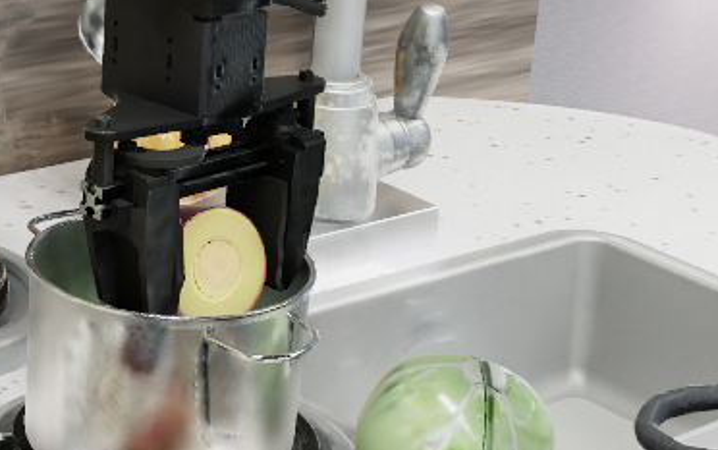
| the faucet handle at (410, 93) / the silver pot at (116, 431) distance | 0.321 m |
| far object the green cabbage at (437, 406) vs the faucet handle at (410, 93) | the faucet handle |
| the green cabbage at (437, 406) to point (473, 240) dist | 0.300 m |
